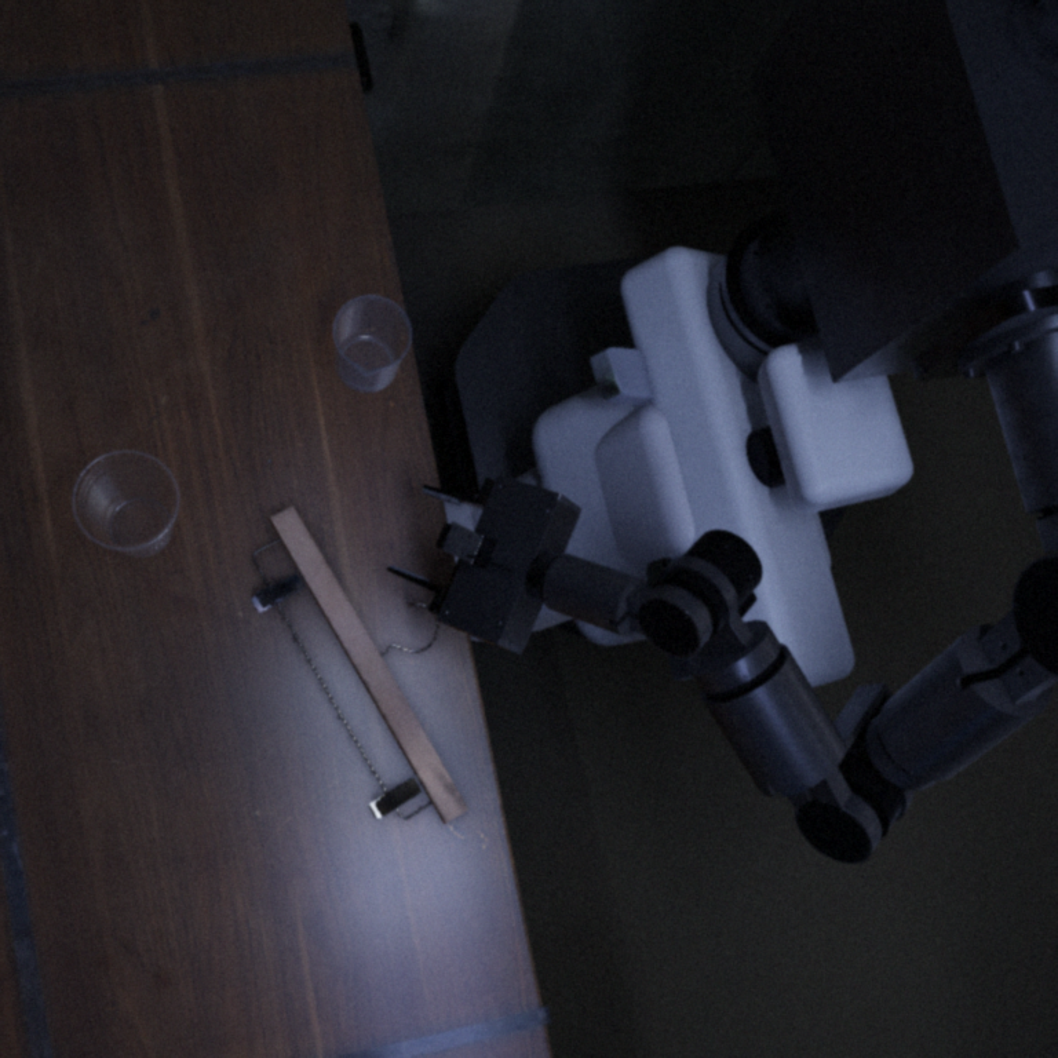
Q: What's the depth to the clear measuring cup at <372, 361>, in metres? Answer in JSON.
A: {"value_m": 1.30}
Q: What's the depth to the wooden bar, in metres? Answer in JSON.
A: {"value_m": 1.21}
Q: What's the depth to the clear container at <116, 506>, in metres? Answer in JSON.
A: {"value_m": 1.21}
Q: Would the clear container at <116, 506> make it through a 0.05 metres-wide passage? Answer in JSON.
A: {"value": false}
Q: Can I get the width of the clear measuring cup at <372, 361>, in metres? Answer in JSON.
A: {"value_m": 0.07}
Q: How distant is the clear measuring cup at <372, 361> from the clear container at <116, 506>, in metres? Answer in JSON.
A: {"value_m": 0.30}
